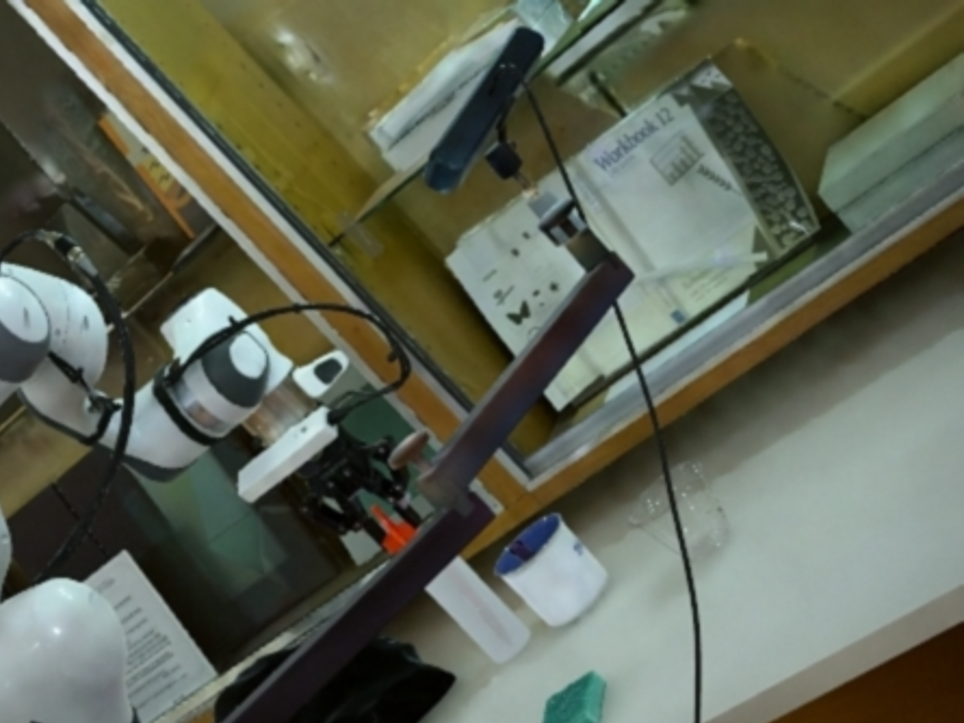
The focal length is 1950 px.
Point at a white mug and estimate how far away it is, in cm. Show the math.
Location: (536, 581)
Endpoints: (524, 600), (581, 543)
Span in pixels = sqrt((581 - 524)^2 + (600 - 543)^2) = 81 px
Physical span: about 8.8 cm
Depth = focal length * physical span / span in pixels = 1950 * 8.8 / 81 = 211.9 cm
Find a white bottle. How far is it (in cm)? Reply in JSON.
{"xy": [479, 622], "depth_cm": 216.2}
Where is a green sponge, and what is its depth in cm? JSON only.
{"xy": [577, 711], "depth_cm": 186.9}
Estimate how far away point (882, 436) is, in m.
1.894
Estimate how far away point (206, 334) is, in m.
2.039
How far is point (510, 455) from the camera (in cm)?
223.7
